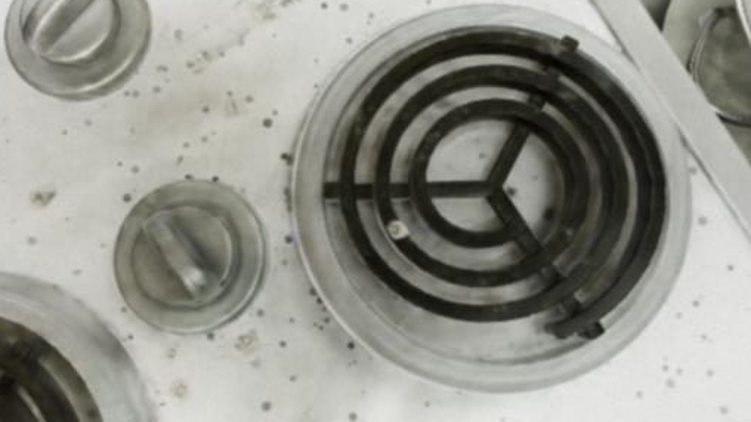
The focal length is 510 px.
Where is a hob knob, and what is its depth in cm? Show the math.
Location: (200, 246)
Endpoints: (131, 256), (236, 256)
Size in pixels = 236 - 131 = 105 px
Real size ≈ 3.5 cm
Depth = focal length · real size / size in pixels = 510 · 3.5 / 105 = 17.0 cm
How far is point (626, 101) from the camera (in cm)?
16.2
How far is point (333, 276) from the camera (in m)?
0.163
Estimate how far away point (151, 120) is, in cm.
18.4
